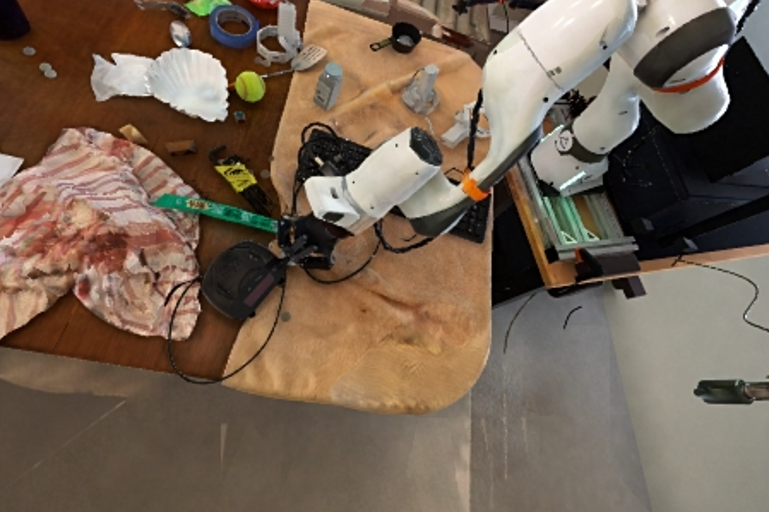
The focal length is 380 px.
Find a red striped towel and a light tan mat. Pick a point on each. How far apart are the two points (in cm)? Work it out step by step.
Red striped towel: at (26, 235), depth ~ 58.4 cm
Light tan mat: at (411, 362), depth ~ 73.7 cm
Difference in the image plane ~ 65.9 cm
Depth difference = 73.7 - 58.4 = 15.3 cm
Total distance = sqrt(difference in the image plane**2 + depth difference**2) = sqrt(65.9**2 + 15.3**2) = 67.7 cm
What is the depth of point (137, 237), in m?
0.630
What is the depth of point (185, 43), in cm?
88.0
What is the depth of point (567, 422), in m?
1.611
